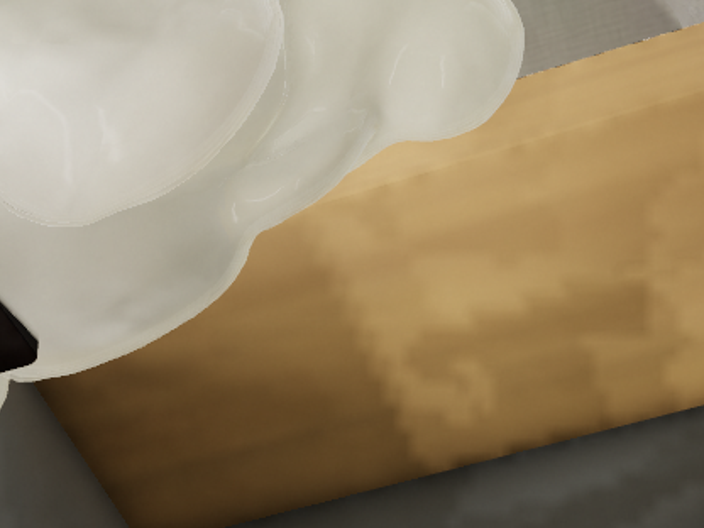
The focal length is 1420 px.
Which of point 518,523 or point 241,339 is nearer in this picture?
point 241,339

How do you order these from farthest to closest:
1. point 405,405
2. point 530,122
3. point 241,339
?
point 405,405 → point 241,339 → point 530,122

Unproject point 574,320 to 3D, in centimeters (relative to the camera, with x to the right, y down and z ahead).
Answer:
(7.9, 2.0, 51.0)

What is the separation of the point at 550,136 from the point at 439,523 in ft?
0.581

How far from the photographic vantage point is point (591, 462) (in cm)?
54.9

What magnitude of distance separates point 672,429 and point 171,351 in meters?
0.195

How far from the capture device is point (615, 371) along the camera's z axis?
1.746 ft

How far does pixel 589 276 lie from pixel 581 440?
9.0 centimetres

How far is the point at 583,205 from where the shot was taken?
1.543 feet

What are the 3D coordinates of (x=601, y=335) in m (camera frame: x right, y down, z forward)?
(0.090, 0.026, 0.517)

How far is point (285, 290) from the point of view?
19.17 inches

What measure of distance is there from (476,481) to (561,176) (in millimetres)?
152

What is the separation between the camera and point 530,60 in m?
1.006

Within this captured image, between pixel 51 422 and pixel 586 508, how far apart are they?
0.201 m

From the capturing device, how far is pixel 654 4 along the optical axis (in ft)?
3.205

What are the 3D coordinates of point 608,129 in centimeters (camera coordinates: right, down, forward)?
(8.0, -4.2, 44.8)

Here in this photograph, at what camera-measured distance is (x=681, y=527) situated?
51.9 cm

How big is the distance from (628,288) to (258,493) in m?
0.172

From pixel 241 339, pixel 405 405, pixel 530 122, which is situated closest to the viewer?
pixel 530 122

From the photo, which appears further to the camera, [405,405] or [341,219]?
[405,405]

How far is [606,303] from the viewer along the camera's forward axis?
0.505 metres

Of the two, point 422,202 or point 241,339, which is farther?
point 241,339

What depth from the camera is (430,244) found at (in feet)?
1.565
